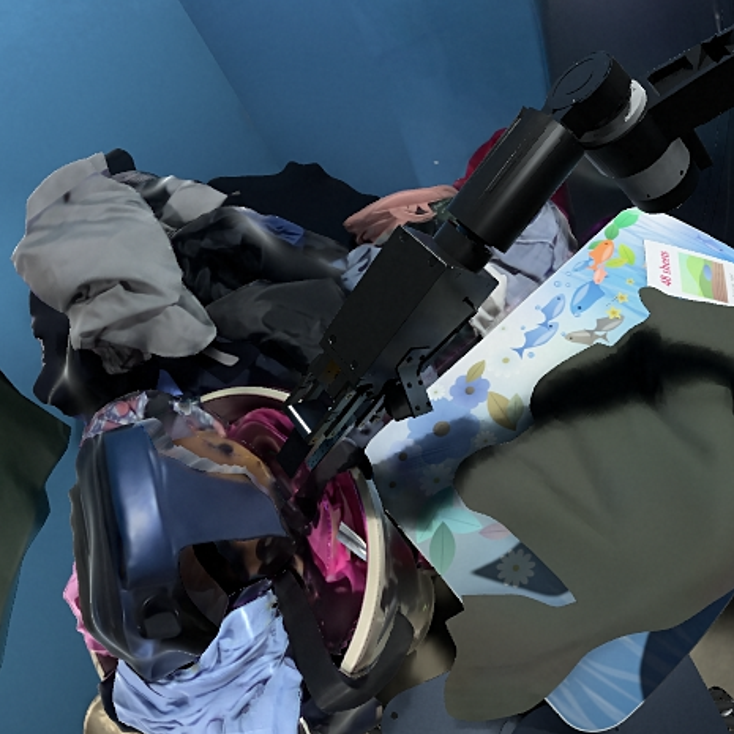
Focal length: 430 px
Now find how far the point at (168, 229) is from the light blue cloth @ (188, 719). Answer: 24.5 inches
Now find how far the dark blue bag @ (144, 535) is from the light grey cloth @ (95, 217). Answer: 17.3 inches
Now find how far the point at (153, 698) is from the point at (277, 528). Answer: 9.0 inches
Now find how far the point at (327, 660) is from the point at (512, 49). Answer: 45.4 inches
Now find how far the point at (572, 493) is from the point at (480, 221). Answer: 9.8 inches
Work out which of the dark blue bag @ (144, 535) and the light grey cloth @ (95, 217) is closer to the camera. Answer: the dark blue bag
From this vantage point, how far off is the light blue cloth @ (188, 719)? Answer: 10.9 inches
